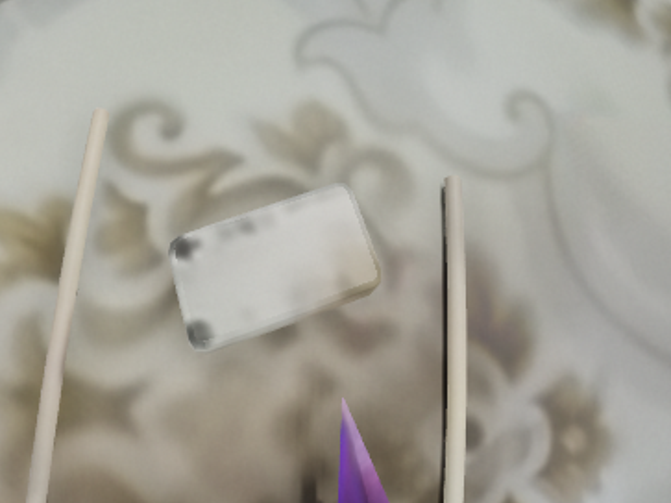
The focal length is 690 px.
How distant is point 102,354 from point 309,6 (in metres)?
0.10

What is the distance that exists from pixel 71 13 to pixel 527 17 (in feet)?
0.41

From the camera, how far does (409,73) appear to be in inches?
6.66

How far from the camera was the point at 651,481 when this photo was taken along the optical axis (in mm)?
143

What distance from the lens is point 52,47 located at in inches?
6.24

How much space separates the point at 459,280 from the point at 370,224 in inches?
0.92

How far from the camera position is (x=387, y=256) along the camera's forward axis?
0.15m

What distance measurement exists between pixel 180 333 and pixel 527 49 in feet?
0.39

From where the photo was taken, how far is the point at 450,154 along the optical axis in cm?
16.3

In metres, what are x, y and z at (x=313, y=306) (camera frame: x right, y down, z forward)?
(-0.004, 0.011, 0.137)

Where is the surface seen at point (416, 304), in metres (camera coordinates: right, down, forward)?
(0.018, 0.011, 0.149)

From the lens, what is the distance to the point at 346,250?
142mm

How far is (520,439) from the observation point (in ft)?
0.47

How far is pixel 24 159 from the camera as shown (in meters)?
0.15

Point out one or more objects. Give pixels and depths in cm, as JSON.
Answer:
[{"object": "thin off-white stick", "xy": [457, 226], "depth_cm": 15.2}, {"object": "thin beige stick", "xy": [50, 404], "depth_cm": 12.6}, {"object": "small white block", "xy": [335, 263], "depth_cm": 14.1}]
